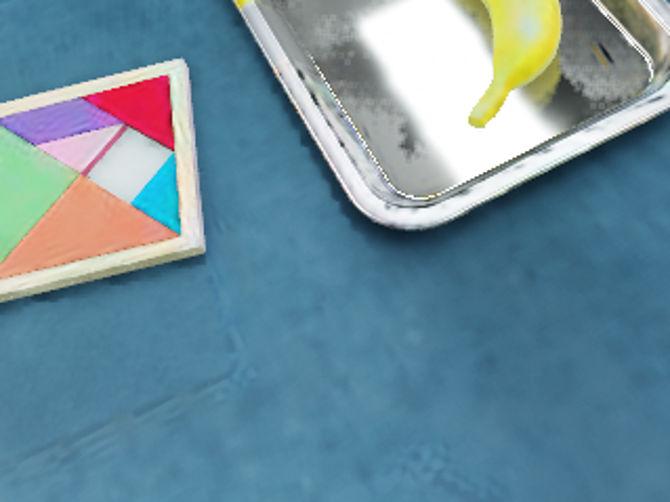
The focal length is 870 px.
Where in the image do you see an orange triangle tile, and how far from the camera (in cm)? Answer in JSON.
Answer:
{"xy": [95, 234], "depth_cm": 43.9}

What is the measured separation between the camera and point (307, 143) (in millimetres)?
448

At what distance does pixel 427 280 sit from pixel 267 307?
76 mm

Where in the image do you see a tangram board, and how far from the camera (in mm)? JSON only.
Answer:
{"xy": [131, 162], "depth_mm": 461}

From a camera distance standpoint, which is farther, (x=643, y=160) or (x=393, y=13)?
(x=393, y=13)

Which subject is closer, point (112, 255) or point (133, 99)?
point (112, 255)

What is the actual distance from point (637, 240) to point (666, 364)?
0.058 meters

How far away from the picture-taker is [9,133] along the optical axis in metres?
0.480

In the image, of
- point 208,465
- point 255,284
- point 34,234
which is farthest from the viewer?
point 34,234

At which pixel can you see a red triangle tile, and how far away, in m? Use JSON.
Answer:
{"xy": [148, 106], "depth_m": 0.469}

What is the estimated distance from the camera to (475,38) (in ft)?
1.489

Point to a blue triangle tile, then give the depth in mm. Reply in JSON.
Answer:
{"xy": [166, 187], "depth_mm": 443}

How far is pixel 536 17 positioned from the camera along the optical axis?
0.413m

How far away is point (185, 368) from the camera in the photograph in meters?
0.407

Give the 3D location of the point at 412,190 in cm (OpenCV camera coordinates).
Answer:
(3.8, -3.0, 42.2)

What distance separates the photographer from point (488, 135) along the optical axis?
427 mm

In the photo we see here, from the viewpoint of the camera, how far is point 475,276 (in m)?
0.397

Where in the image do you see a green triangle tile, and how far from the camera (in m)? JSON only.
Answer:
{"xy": [28, 190], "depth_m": 0.460}

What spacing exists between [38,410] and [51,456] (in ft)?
0.078

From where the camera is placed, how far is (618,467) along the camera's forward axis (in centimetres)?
34.9

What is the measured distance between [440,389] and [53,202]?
0.221 meters

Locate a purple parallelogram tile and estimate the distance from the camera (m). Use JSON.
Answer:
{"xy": [57, 116], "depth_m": 0.478}

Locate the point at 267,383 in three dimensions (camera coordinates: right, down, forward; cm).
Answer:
(-3.0, 5.9, 39.6)
